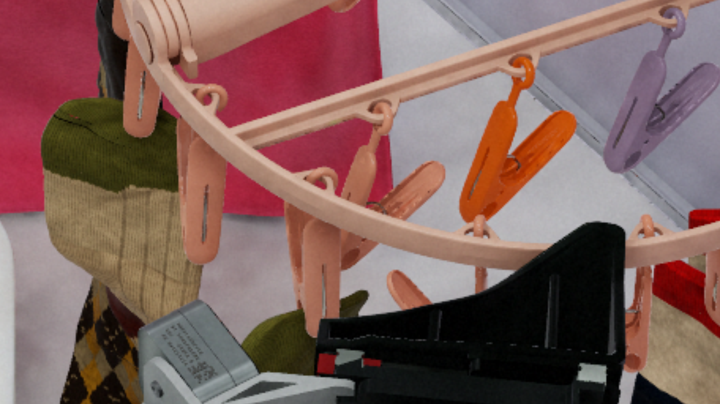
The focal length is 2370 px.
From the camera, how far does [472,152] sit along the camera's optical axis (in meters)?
1.381

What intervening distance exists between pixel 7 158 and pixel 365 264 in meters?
0.203

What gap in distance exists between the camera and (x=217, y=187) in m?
0.908

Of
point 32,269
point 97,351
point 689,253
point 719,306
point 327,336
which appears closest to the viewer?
point 327,336

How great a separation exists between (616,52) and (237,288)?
0.965ft

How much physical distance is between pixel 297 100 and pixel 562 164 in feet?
0.636

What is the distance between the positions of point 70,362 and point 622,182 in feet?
1.156

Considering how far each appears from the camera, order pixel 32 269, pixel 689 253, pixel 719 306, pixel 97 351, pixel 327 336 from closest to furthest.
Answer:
pixel 327 336 < pixel 689 253 < pixel 719 306 < pixel 97 351 < pixel 32 269

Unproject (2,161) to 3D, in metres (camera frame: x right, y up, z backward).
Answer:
(-0.194, 0.022, -1.286)

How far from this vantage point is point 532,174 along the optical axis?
0.938 meters

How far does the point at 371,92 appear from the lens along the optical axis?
0.884 metres

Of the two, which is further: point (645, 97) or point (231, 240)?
point (231, 240)

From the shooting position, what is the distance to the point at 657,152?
1.421 meters

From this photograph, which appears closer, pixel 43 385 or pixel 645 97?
pixel 645 97

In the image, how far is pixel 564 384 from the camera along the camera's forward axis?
0.778 m

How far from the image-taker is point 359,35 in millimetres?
1232

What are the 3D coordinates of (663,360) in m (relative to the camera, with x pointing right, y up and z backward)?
(0.125, -0.065, -0.967)

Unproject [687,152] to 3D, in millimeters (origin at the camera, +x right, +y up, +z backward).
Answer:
(194, 29, -1399)

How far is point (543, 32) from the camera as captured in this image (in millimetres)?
907

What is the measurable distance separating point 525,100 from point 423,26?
86mm

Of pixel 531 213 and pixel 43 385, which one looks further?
pixel 531 213

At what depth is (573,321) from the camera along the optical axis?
0.812 m

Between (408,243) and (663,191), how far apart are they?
22.74 inches
